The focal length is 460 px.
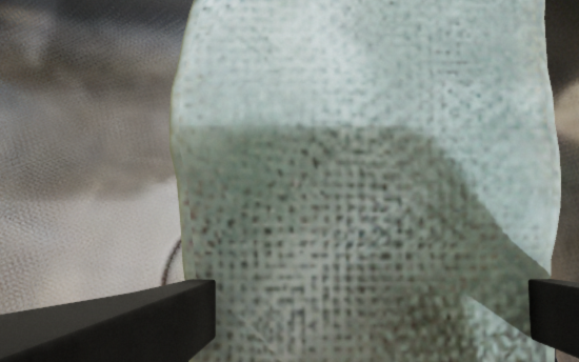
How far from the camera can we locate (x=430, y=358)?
76 millimetres

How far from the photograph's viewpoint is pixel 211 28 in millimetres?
79

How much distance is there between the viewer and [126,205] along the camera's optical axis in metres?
0.27

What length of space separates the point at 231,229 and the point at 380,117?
0.103ft

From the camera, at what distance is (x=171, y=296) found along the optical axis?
0.06 m

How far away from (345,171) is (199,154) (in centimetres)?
2.5

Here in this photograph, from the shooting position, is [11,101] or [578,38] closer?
[578,38]

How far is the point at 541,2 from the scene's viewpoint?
3.14 inches

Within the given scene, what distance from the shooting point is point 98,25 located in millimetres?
262

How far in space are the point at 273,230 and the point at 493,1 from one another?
0.06 meters

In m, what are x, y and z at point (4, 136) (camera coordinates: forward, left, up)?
(0.277, 0.167, 0.026)

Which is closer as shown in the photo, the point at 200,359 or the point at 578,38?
the point at 200,359

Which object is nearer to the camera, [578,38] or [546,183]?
[546,183]

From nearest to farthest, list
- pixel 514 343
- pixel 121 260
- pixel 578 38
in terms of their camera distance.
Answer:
pixel 514 343 → pixel 578 38 → pixel 121 260

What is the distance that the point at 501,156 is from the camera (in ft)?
0.25

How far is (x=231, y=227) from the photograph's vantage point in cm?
7.8

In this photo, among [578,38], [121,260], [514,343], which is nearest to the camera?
[514,343]

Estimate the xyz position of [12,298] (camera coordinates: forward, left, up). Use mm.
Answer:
(260, 152, -64)

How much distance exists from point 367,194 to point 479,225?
0.02m

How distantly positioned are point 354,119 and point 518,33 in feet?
0.11

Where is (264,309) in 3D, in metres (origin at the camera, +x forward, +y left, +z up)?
(0.077, 0.004, -0.021)

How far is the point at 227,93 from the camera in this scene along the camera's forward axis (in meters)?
0.08

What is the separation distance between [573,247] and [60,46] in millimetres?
314
